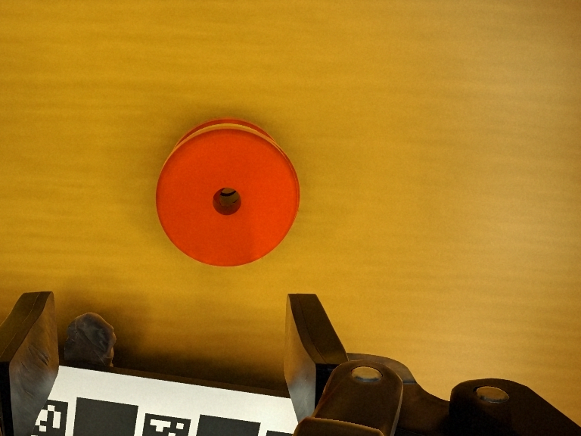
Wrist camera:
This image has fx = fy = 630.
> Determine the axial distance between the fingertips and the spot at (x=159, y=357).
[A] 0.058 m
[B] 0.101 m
[A] 0.058 m
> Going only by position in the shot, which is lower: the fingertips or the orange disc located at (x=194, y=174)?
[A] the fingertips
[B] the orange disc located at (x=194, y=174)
[A] the fingertips
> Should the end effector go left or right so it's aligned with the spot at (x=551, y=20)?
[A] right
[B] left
[A] right
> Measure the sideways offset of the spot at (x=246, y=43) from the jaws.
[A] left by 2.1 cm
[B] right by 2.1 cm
[B] right by 2.1 cm
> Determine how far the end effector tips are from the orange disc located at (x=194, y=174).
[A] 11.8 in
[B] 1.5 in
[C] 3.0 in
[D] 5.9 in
[B] 1.5 in
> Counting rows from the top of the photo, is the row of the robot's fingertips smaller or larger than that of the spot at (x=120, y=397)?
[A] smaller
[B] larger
[A] smaller
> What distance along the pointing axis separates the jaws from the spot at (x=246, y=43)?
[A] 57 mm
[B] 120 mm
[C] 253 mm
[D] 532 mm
[A] 57 mm
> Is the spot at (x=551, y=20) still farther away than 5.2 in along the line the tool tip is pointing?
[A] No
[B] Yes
[A] No
